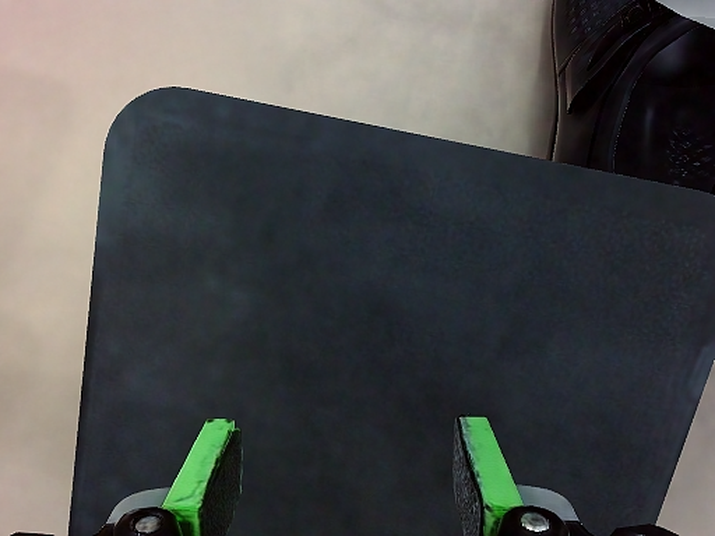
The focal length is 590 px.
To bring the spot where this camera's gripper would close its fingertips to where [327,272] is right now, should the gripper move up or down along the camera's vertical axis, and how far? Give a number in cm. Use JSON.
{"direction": "up", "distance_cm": 4.7}

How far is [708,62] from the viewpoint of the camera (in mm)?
287

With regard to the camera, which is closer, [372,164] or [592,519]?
[372,164]

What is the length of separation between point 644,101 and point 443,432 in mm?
197

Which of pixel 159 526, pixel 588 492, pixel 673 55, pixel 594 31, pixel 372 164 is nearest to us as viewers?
pixel 159 526

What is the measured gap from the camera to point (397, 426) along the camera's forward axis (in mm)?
207

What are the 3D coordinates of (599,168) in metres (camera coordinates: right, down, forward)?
(0.096, -0.039, 0.232)

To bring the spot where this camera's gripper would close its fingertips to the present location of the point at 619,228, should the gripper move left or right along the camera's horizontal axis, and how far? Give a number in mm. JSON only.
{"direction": "right", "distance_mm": 88}

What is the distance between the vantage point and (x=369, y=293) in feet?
0.64

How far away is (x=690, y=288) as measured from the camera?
0.644ft

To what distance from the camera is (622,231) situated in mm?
192

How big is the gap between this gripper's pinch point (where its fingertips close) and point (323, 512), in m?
0.07

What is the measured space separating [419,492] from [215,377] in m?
0.09

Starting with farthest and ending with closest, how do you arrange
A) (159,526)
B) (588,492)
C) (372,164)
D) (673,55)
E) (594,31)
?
1. (673,55)
2. (594,31)
3. (588,492)
4. (372,164)
5. (159,526)

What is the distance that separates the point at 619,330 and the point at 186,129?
157 mm

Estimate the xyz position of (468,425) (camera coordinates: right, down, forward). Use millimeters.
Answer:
(28, 40, 148)

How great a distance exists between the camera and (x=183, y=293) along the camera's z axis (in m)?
0.20

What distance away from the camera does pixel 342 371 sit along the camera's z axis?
0.20m

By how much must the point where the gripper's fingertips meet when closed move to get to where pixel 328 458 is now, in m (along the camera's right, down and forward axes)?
(-0.008, 0.020, 0.050)

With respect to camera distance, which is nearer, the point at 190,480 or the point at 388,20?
the point at 190,480

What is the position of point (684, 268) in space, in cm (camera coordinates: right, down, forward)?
(10.9, 0.0, 19.5)

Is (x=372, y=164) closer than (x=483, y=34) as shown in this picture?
Yes

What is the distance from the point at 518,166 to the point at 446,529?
0.13m

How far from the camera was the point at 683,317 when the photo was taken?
7.82 inches

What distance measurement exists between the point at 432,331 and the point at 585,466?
0.08 meters

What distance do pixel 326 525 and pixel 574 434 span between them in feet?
0.32

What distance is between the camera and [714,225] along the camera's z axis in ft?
0.63
